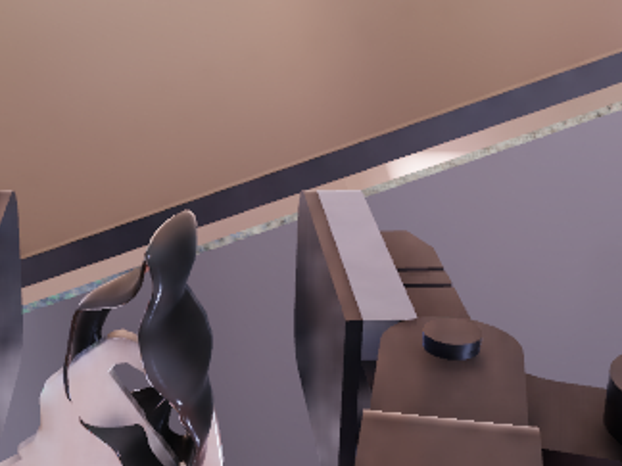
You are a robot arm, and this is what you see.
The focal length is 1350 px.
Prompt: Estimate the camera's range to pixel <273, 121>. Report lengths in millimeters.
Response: Looks like 255 mm.

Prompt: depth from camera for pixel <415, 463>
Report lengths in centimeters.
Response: Estimated at 9.0 cm.

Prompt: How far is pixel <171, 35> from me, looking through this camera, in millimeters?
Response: Looks like 351 mm.

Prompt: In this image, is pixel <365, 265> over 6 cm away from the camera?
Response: yes

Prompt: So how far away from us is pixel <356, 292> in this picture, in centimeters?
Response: The camera is 12.8 cm from pixel <356, 292>.

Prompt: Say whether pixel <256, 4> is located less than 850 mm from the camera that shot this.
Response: yes

